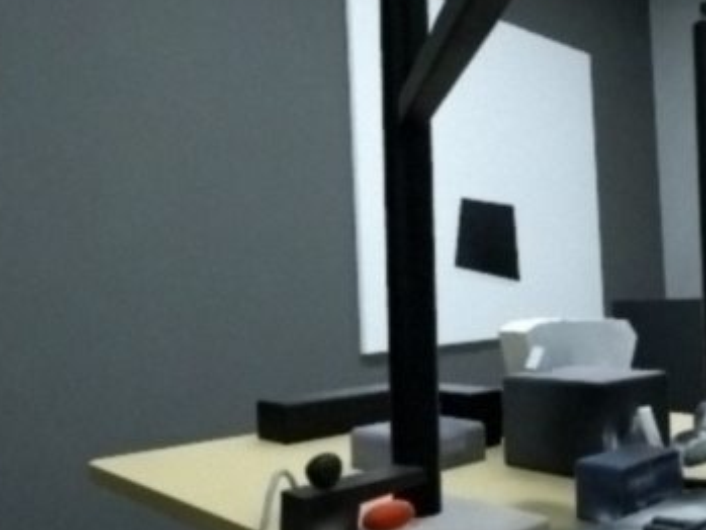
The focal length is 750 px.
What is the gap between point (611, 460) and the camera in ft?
1.74

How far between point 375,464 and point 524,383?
159mm

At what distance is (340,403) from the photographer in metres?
0.90

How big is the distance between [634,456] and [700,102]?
0.57 metres

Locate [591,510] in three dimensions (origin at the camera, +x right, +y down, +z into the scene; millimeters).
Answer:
(170, 174, 524)

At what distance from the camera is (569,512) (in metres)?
0.56

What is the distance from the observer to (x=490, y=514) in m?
0.51

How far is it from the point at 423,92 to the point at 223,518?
35.4 centimetres

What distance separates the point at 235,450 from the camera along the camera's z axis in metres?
0.83

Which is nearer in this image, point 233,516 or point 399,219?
point 399,219

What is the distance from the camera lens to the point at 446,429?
71.5 cm

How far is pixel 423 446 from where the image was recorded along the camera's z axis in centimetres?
51.0

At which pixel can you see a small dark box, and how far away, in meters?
[656,466], 0.535 meters

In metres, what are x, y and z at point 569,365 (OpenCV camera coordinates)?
(0.237, 0.109, 0.809)

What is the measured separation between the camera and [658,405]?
2.264ft

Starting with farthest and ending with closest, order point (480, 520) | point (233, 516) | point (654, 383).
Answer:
point (654, 383)
point (233, 516)
point (480, 520)
